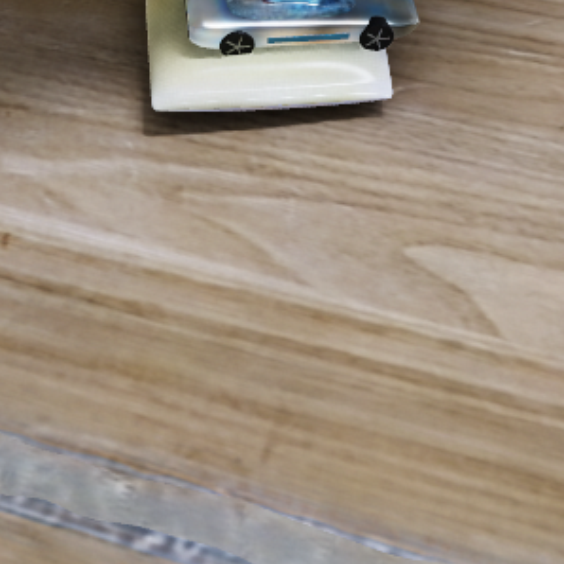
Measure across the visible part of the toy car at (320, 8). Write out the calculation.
Actual span ~ 7.6 cm
Endpoints: (185, 13), (414, 5)
Span in the image = sqrt((414 - 185)**2 + (13 - 5)**2) = 229 px
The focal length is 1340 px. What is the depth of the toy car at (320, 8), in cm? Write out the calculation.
Distance from the camera = focal length * actual span / span in the image = 1340 * 7.6 / 229 = 44.5 cm
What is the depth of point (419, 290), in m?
0.384
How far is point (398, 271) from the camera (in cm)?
38.9
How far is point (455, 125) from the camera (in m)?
0.428
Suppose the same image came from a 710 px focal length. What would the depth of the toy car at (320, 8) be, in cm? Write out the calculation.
Distance from the camera = focal length * actual span / span in the image = 710 * 7.6 / 229 = 23.6 cm
